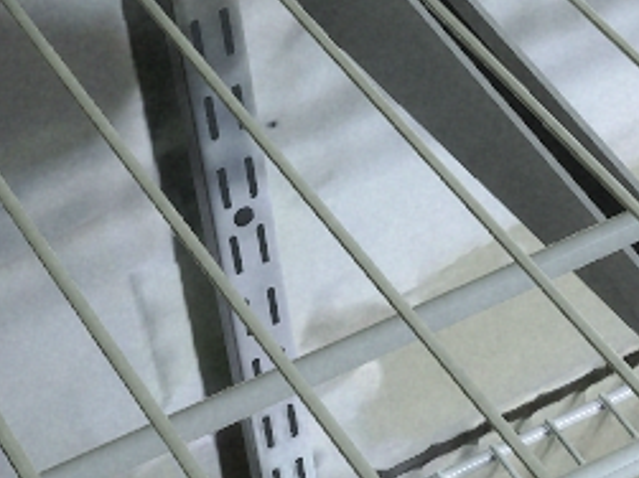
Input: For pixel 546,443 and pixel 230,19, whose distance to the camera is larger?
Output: Pixel 546,443
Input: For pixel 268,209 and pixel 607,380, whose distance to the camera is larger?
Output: Pixel 607,380
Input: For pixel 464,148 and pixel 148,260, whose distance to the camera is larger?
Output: Pixel 148,260
